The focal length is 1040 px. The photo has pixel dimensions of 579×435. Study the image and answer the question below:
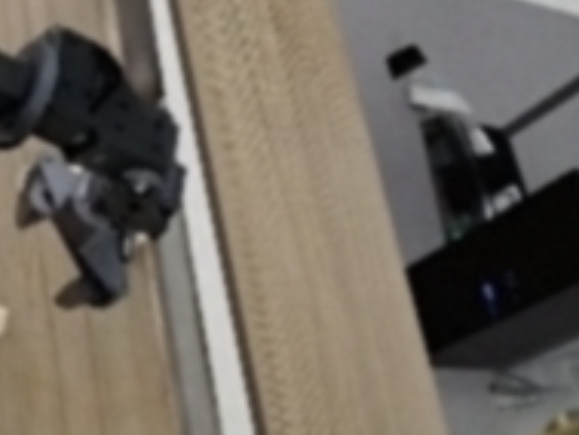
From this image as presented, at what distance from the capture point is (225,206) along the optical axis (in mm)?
822

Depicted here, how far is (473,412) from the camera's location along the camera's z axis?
7.056 ft

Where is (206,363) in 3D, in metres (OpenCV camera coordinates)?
(-0.073, 0.127, 0.910)

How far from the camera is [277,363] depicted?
2.572 ft

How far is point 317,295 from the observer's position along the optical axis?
839 millimetres

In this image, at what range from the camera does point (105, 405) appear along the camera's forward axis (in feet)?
2.729

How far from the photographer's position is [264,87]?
2.994ft

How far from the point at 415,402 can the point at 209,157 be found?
10.03 inches

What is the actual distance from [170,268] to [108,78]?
441mm

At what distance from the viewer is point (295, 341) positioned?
2.638 feet

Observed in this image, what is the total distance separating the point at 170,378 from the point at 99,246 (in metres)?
0.285

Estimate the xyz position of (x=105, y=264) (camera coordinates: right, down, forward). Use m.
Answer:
(-0.111, 0.029, 0.619)

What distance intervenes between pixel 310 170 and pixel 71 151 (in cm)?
40.3

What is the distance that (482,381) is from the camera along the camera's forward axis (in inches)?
86.89

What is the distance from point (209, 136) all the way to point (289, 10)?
196mm

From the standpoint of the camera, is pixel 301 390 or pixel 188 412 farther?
pixel 188 412

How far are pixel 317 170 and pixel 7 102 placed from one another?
0.458 m

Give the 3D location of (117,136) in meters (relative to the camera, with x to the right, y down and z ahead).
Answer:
(-0.084, -0.040, 0.500)

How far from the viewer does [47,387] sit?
80.8cm
